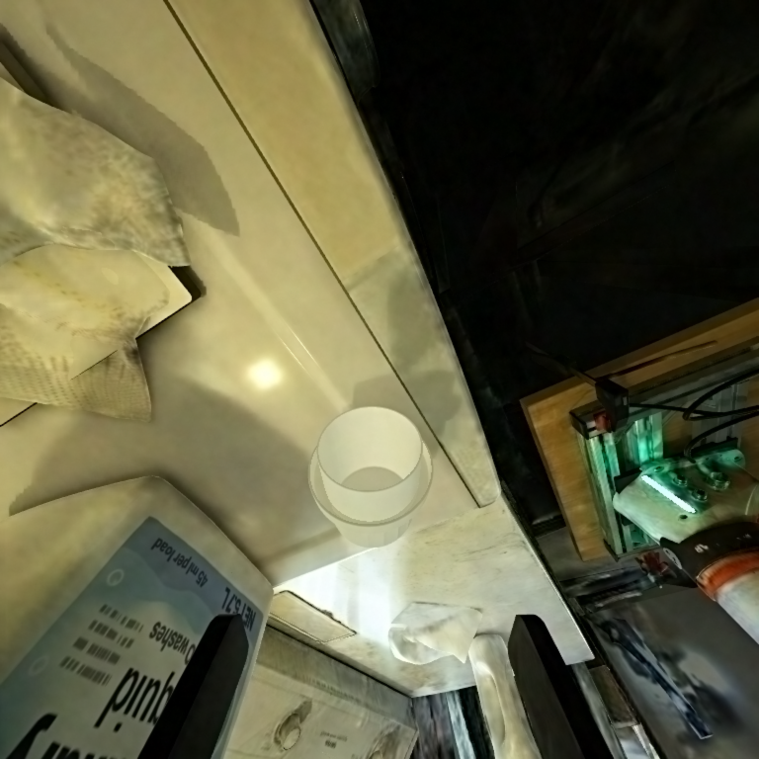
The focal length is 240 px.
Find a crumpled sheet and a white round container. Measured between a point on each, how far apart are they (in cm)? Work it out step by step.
Crumpled sheet: pixel (450, 623), depth: about 49.1 cm
White round container: pixel (383, 478), depth: about 18.4 cm
Gap across the image: about 43.8 cm
Depth gap = 49.1 - 18.4 = 30.7 cm
Straight-line distance = sqrt(gap across the image^2 + depth gap^2) = sqrt(43.8^2 + 30.7^2) = 53.5 cm
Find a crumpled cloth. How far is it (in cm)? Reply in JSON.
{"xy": [86, 207], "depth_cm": 8.9}
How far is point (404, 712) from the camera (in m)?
0.663
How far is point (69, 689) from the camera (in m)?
0.119
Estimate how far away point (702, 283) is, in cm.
48.8
